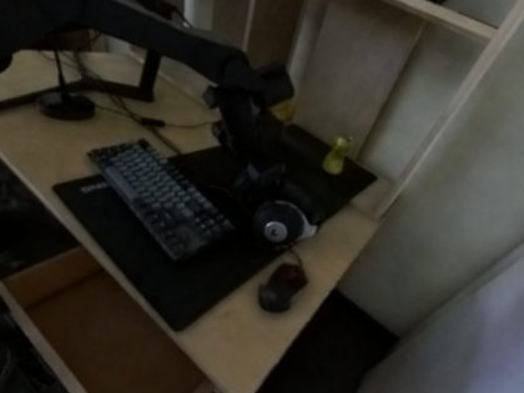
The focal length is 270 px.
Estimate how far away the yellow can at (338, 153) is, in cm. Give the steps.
Actual span: about 13.1 cm
Opposite edges: (329, 173), (348, 134)
Span in pixels = sqrt((348 - 329)^2 + (173 - 134)^2) = 43 px
Depth = focal length * actual span / span in pixels = 270 * 13.1 / 43 = 82.3 cm
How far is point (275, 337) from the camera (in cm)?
45.1
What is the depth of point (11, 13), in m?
0.232
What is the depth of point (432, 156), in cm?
90.1
